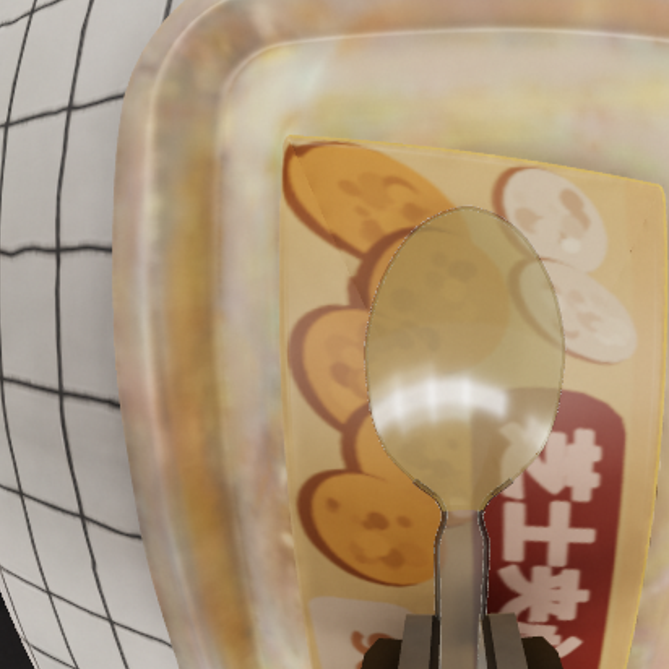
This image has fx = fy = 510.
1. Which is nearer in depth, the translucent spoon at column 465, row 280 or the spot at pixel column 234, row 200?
The translucent spoon at column 465, row 280 is the nearer one.
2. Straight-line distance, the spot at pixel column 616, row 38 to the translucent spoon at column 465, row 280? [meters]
0.081m or so.
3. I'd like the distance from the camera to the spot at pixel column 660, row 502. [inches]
I'd estimate 4.0in.
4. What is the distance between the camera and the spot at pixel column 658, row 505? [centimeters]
It's 10.3cm away.
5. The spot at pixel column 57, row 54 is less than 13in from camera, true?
Yes.
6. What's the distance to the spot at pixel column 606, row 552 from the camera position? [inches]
Somewhere near 3.6in.
